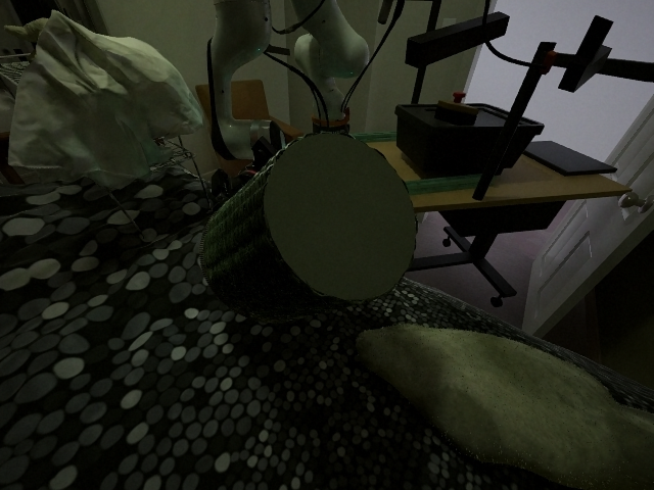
How much distance separates the camera from the white cloth @ (92,103)? Around 499 millimetres.
How much distance separates the camera from pixel (288,430)? Around 377 millimetres.
How much distance separates the camera from the closed laptop @ (566,167)? Around 1049 millimetres.
How much distance separates the camera from pixel (427,461)? Around 338 millimetres.
How much distance separates the camera from pixel (442,44)? Around 354 millimetres.
How much distance separates the camera from the wicker basket @ (325,203)? Around 270 millimetres.
Pixel (167,301) — depth? Somewhere near 562 millimetres.
